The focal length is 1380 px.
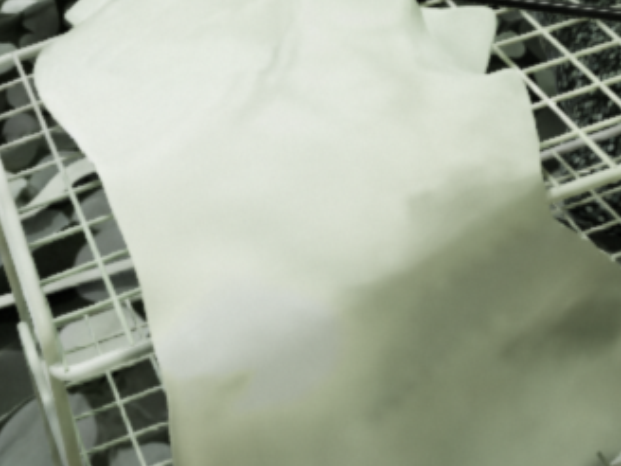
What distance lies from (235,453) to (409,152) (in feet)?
0.459

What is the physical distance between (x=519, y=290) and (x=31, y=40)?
2.576 ft

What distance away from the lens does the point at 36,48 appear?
28.67 inches

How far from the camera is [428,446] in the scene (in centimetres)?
63.2

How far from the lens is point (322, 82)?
588 mm

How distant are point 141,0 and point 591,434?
0.314 metres

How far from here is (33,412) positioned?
3.158 feet

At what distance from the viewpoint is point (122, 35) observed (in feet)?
2.146

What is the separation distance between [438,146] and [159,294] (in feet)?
0.428

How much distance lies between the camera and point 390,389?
589 mm

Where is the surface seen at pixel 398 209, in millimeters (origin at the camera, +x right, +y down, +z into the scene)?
(35, -10, 556)

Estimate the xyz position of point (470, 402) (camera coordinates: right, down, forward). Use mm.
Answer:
(72, 76, 637)

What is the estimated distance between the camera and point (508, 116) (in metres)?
0.585

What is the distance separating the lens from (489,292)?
0.598 m
